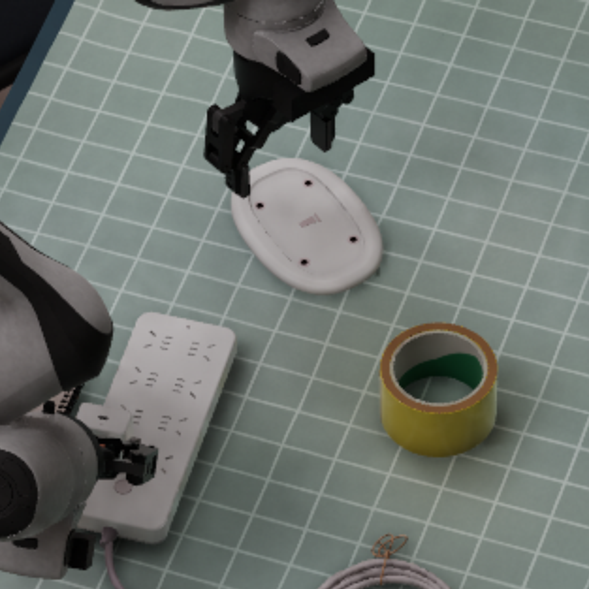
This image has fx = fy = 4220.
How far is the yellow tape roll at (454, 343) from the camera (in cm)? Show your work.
Real size ≈ 11.6 cm
Edges: (438, 322), (438, 457)
Size in pixels = 457 − 322 = 135 px
Distance from the camera = focal length × real size ÷ size in pixels = 4220 × 11.6 ÷ 135 = 362.6 cm
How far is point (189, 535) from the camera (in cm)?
355.7
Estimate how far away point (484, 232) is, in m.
3.744
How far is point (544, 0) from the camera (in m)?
3.912
